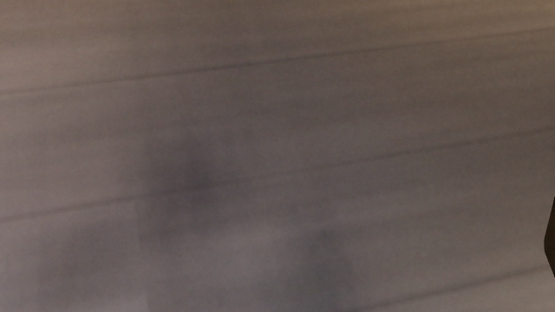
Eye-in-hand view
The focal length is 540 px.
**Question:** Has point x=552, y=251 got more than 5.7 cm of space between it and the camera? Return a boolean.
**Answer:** true

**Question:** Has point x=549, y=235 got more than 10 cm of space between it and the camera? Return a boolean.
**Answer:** false

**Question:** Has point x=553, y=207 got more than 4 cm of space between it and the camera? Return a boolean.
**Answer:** true

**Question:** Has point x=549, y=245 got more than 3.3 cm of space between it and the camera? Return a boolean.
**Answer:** true

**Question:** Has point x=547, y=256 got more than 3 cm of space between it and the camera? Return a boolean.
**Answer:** true

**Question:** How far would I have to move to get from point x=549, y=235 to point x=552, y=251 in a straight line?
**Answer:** 2 mm or so.

